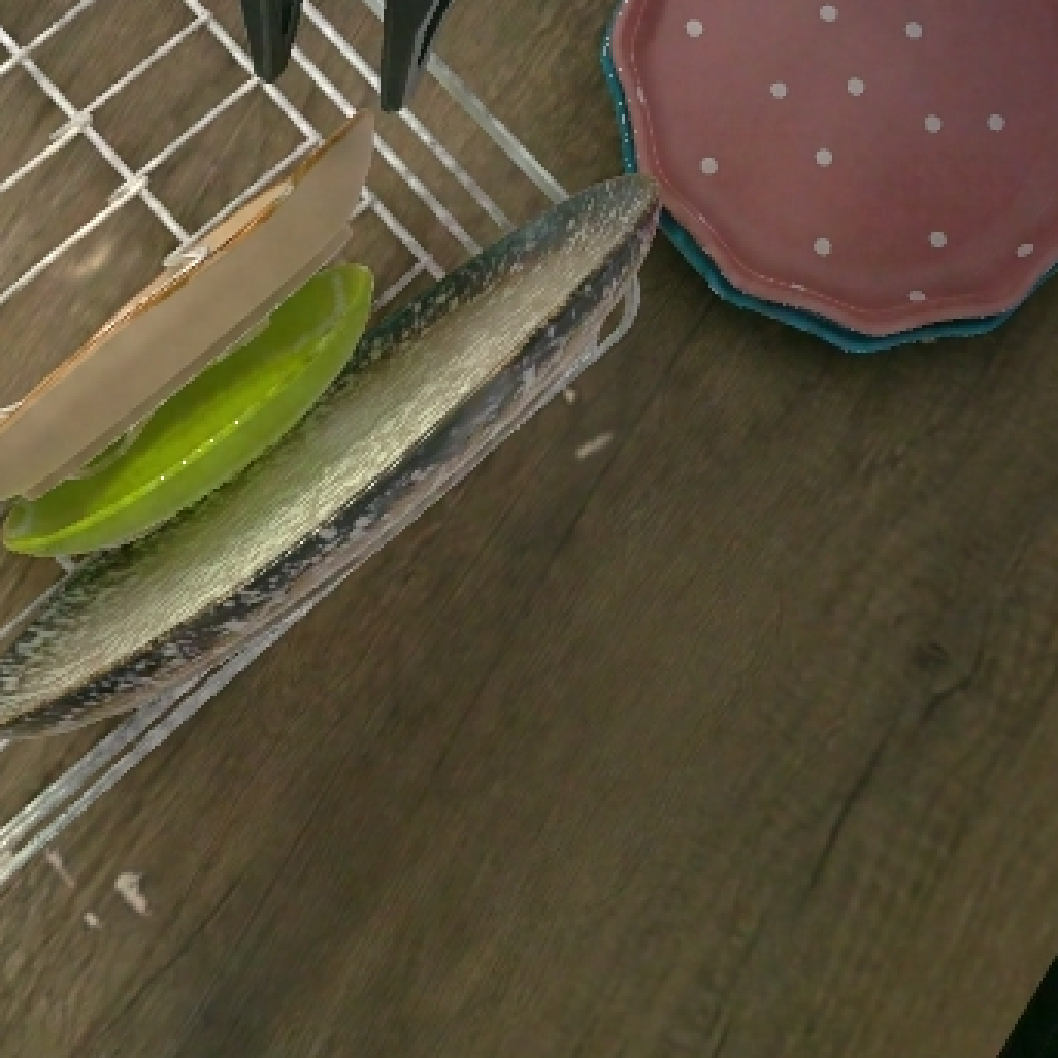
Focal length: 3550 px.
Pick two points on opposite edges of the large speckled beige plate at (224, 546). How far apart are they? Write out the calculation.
True size ≈ 24.6 cm
Opposite edges: (17, 739), (661, 197)
Size in the image = √((661 − 17)² + (739 − 197)²) = 842 px
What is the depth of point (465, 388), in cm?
108.7
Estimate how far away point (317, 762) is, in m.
1.244
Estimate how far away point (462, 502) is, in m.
1.271
